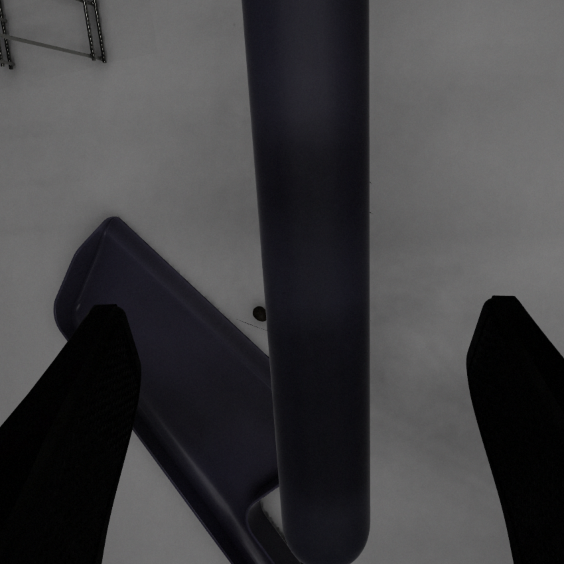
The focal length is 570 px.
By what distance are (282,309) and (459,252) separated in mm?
221

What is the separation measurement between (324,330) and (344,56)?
0.212ft

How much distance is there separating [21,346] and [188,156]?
0.717 ft

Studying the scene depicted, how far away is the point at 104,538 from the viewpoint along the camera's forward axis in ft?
0.351

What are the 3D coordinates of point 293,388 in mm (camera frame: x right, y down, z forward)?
(3, 28, 150)

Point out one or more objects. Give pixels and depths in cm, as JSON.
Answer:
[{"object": "silver wire rack", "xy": [89, 29], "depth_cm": 38.2}]

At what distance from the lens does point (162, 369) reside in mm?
416

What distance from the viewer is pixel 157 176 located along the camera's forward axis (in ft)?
1.305

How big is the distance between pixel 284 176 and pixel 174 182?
0.279 meters

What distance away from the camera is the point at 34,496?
79 millimetres

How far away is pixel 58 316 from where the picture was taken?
16.53 inches

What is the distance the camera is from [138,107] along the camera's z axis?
0.394 metres

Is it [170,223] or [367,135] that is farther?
[170,223]

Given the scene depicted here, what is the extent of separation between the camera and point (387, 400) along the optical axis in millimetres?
368

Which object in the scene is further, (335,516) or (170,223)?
(170,223)

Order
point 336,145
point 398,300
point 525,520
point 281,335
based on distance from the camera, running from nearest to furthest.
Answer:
point 525,520
point 336,145
point 281,335
point 398,300

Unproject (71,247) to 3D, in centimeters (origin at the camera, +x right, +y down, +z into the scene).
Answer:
(-15.9, -2.6, 43.4)

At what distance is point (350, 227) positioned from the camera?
13.4 centimetres
